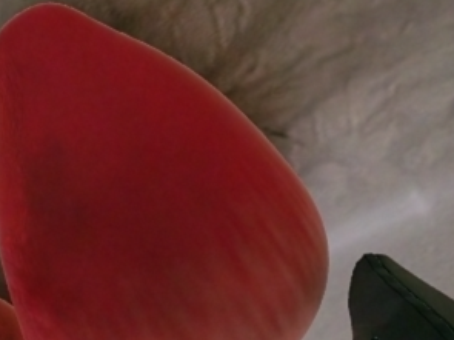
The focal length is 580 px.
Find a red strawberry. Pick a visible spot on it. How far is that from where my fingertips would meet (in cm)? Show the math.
Where the fingertips would meet: pixel (164, 295), depth ≈ 9.9 cm
Red strawberry: pixel (159, 311), depth ≈ 8.9 cm
Ahead = object depth - fingertip depth = 8.9 - 9.9 = -1.0 cm
Right of the fingertips ≈ -0.1 cm
Down from the fingertips ≈ 0.1 cm
Straight-line distance = √(ahead² + right² + down²) = √((-1.0)² + (-0.1)² + 0.1²) = 1.0 cm
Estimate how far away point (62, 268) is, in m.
0.092
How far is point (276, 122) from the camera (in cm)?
12.5
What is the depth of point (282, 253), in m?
0.092
